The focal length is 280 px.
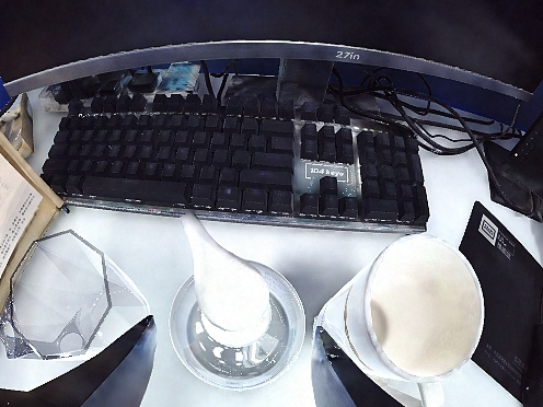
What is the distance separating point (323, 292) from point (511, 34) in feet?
1.097

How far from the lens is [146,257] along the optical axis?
0.794 feet

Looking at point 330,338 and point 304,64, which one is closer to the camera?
point 330,338

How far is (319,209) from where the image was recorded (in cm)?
25.9

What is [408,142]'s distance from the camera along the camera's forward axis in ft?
0.911

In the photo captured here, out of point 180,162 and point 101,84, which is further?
point 101,84

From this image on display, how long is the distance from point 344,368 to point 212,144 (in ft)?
0.755

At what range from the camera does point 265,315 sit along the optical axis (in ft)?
0.367

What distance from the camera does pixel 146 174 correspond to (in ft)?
0.797

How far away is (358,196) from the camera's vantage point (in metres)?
0.267

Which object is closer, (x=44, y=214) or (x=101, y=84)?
(x=44, y=214)

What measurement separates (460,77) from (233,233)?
289 millimetres

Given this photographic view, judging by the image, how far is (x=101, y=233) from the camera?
9.73 inches

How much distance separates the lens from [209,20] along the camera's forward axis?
16.3 cm

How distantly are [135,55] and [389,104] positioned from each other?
1.230ft

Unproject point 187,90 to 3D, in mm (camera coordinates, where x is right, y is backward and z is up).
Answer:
(-104, -318, 142)

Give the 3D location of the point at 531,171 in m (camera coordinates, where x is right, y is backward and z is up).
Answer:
(0.412, -0.301, 0.048)
